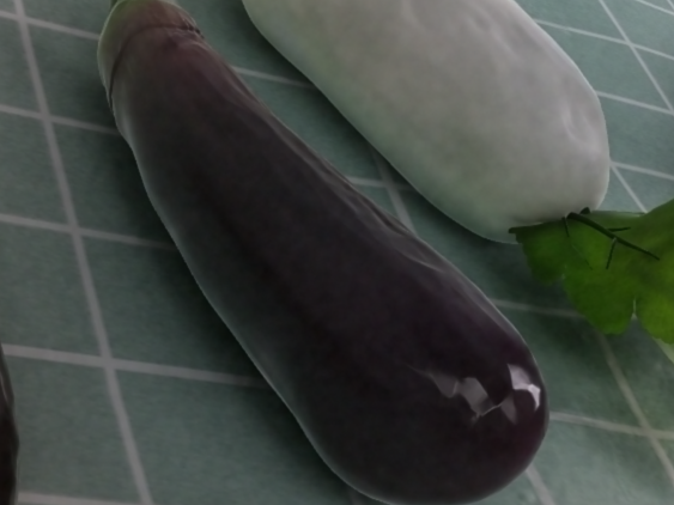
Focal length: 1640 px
depth reading for the white radish located at (431, 56): 0.410 m.
range to the surface at (612, 482): 0.371 m.
Euclidean the white radish located at (431, 56)–the surface at (518, 274): 0.061 m.
proximity winner the surface at (445, 205) vs the surface at (516, 451): The surface at (516, 451).
viewer distance to the surface at (595, 133): 0.414 m.
farther target (the surface at (59, 371), the surface at (518, 274)): The surface at (518, 274).
